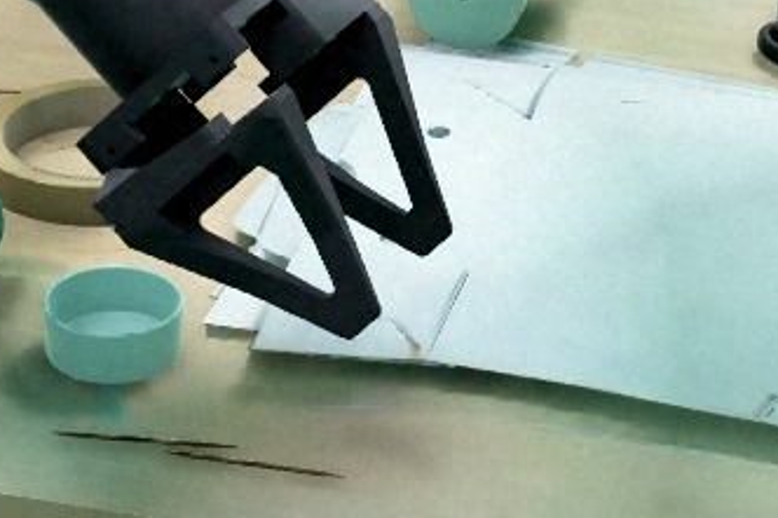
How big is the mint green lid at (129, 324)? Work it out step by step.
Real size ≈ 4.8 cm
Edge pixels: (44, 324), (182, 324)
Apparent size = 182 − 44 = 138 px
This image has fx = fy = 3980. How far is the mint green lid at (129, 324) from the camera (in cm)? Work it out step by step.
Distance from the camera = focal length × real size ÷ apparent size = 3980 × 4.8 ÷ 138 = 138.4 cm
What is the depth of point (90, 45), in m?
1.249
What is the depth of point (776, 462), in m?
1.362
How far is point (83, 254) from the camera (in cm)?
146.6
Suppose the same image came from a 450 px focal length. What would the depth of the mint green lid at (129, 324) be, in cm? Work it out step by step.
Distance from the camera = focal length × real size ÷ apparent size = 450 × 4.8 ÷ 138 = 15.7 cm
